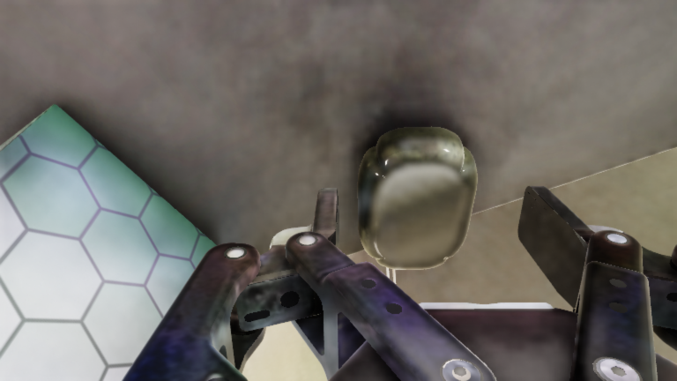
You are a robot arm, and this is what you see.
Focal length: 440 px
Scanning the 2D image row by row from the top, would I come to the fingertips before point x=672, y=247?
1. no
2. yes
2.

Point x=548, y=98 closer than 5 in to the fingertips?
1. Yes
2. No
1.

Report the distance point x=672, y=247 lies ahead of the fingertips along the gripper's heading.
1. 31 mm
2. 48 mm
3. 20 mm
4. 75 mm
4.

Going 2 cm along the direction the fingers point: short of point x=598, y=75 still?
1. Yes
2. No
2.

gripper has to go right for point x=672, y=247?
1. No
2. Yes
2.

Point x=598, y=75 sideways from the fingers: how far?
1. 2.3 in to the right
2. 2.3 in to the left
1.

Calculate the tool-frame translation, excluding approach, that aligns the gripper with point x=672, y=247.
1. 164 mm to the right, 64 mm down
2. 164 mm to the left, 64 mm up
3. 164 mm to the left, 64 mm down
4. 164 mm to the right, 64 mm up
1.

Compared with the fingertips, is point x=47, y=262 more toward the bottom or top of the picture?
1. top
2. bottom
2.

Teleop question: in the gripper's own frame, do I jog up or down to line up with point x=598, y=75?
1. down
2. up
2.

